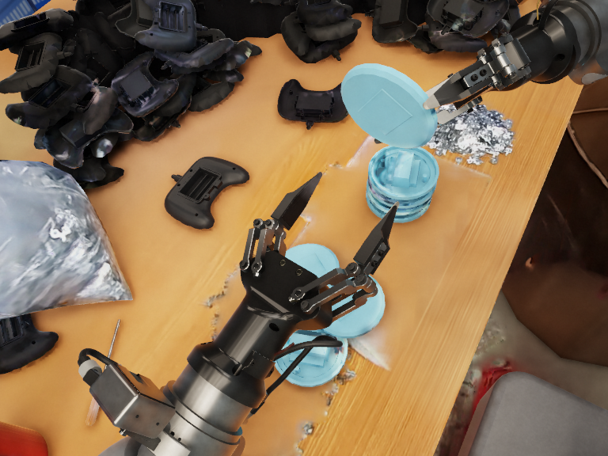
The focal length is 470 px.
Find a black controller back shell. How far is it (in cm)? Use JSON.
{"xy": [187, 198], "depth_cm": 67.5}
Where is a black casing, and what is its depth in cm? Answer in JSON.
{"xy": [26, 31], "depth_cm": 73.1}
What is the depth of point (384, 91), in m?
0.374
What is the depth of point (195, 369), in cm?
35.0
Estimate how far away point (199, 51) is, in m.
0.741
